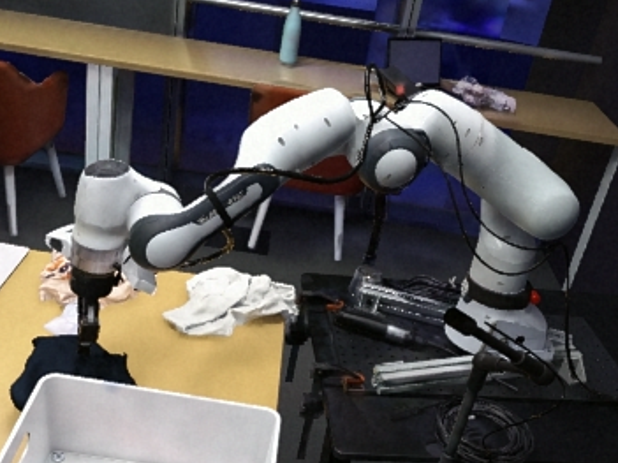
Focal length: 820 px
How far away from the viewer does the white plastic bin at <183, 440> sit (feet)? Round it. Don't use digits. four feet
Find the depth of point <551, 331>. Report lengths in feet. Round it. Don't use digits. six feet
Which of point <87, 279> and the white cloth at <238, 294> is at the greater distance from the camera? the white cloth at <238, 294>
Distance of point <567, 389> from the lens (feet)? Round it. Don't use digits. five feet
